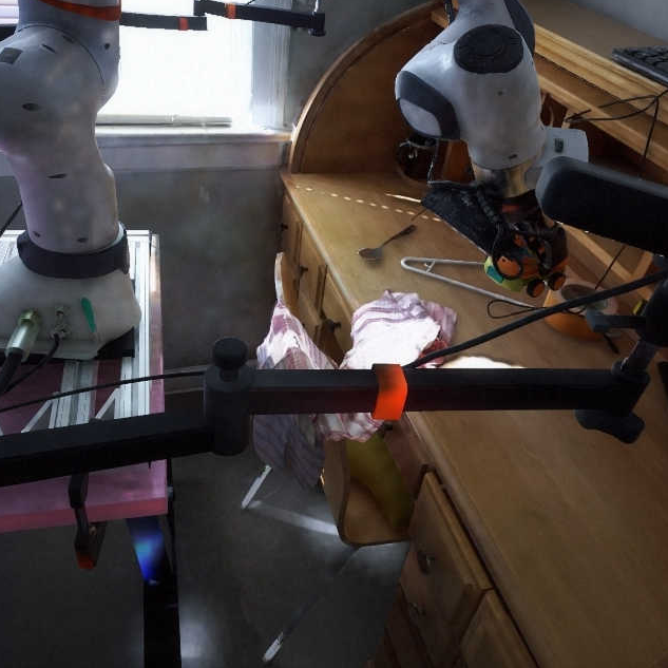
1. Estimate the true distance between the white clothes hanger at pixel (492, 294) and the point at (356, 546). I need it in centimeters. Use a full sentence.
distance from the white clothes hanger at pixel (492, 294) to the point at (356, 546) is roughly 51.2 cm
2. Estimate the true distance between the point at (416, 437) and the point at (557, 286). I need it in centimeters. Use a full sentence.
distance from the point at (416, 437) to the point at (557, 286) is roughly 29.7 cm
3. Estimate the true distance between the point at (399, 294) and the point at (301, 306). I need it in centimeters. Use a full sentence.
distance from the point at (399, 294) to the point at (301, 306) is roughly 43.4 cm
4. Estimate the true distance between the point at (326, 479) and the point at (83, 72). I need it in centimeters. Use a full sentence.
distance from the point at (326, 479) to the point at (83, 72) is roughly 68.6 cm
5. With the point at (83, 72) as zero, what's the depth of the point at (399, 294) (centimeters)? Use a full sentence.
The depth of the point at (399, 294) minus the depth of the point at (83, 72) comes out to 41.1 cm.
